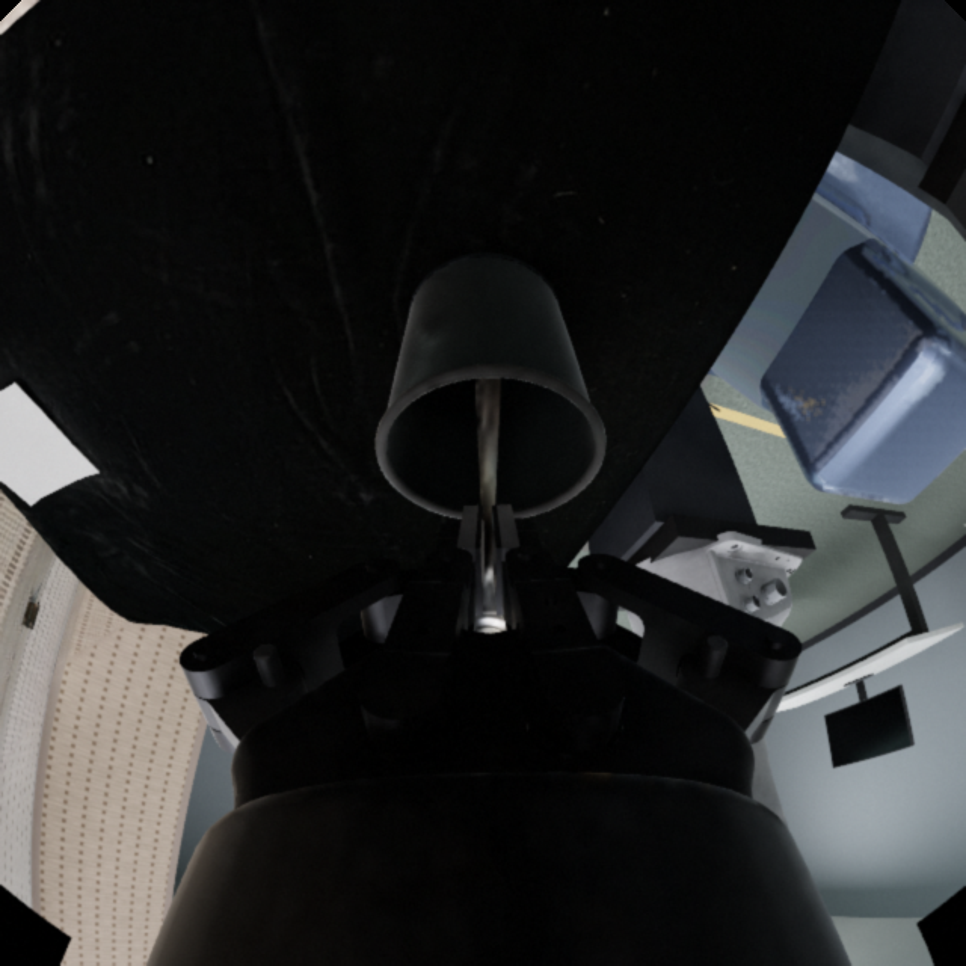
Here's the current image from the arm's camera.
The end effector points straight at the white napkin located at x=41, y=453 after shifting 16.6 inches to the left and 0.1 inches up.
